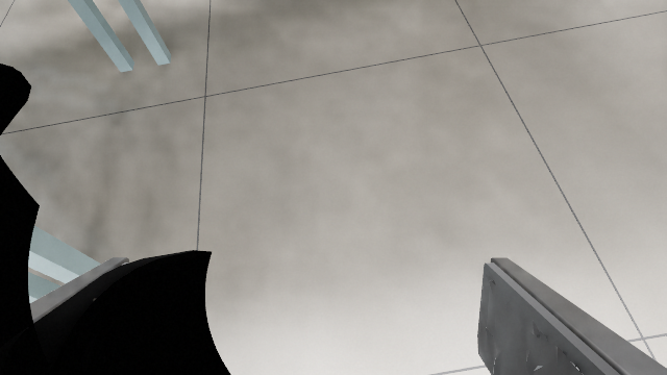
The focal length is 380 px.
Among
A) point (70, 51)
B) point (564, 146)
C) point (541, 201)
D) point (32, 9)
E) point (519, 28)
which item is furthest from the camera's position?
point (32, 9)

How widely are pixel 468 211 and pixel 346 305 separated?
327mm

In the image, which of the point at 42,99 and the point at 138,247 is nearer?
the point at 138,247

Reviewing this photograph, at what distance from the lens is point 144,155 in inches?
39.52

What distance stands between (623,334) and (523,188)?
0.32 m

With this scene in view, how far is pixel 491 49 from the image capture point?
107.5 centimetres

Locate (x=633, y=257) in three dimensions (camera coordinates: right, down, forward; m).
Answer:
(0.574, 0.135, 0.732)

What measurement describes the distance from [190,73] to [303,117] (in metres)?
0.42

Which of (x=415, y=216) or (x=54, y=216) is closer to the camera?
(x=415, y=216)

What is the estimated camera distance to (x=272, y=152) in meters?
0.96

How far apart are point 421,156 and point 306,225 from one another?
1.040 feet

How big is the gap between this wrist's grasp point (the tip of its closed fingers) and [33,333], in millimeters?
83

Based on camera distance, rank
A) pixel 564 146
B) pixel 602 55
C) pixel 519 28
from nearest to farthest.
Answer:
pixel 564 146
pixel 602 55
pixel 519 28

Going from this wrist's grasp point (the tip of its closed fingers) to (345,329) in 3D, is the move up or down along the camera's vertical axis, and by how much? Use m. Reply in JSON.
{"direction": "down", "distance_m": 0.238}

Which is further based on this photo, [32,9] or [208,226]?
[32,9]

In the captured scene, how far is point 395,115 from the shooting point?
3.231ft

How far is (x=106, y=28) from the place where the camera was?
1087mm

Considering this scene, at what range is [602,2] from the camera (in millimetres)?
1129

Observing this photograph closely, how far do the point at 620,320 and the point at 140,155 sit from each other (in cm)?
111.6

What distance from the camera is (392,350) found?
0.69 metres

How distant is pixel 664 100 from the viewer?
918mm

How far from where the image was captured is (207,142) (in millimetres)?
1005

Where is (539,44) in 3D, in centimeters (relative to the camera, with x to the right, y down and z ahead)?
(57.4, -39.9, 106.5)

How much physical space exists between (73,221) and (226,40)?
69.6 centimetres

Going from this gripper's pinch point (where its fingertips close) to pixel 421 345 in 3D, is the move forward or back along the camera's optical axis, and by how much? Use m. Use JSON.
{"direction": "forward", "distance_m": 0.597}

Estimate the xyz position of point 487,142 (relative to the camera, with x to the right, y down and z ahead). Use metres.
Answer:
(0.366, -0.108, 0.909)

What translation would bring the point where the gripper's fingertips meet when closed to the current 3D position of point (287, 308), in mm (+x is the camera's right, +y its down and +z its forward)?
(-85, 209, 658)
